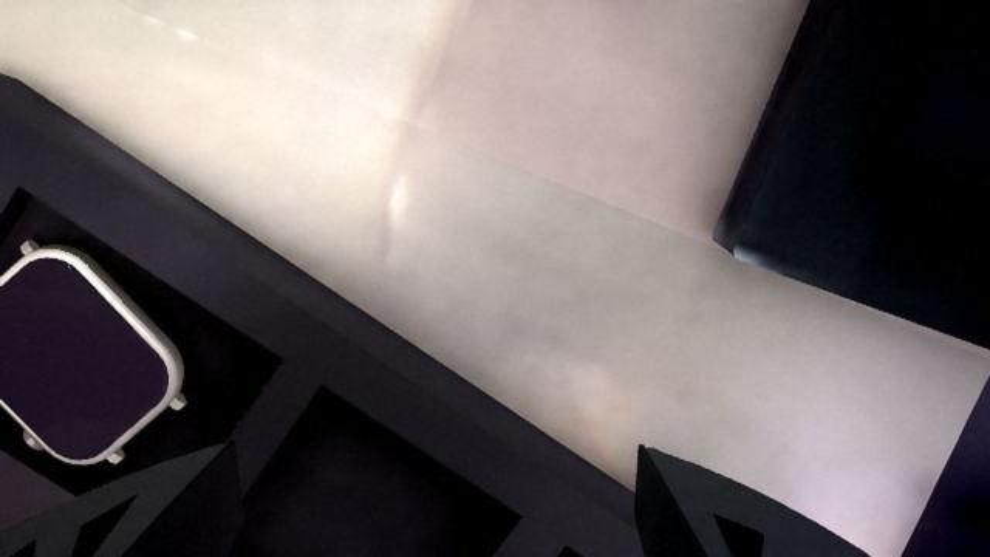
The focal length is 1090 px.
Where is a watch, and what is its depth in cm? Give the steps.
Location: (105, 379)
Opposite edges: (11, 413), (131, 298)
Size in the image = √((131 - 11)² + (413 - 298)²) = 166 px
Real size ≈ 3.7 cm
Distance from the camera = focal length · real size / size in the image = 1090 · 3.7 / 166 = 24.3 cm
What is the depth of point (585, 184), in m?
0.259
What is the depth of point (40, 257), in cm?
23.5
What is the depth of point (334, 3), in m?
0.250
